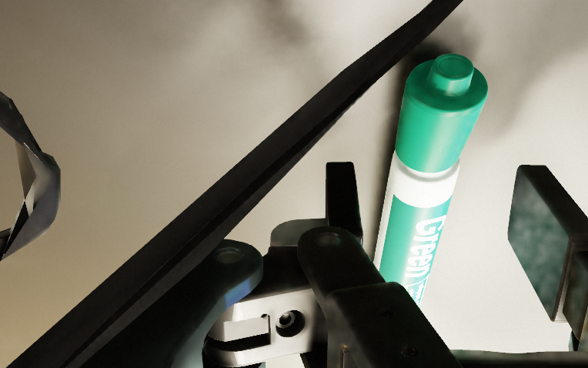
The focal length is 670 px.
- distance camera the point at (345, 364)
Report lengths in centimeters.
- 10 centimeters from the camera.
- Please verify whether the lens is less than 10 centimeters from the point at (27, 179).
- yep
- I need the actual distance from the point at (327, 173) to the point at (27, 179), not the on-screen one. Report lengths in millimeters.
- I'd say 93 millimeters.
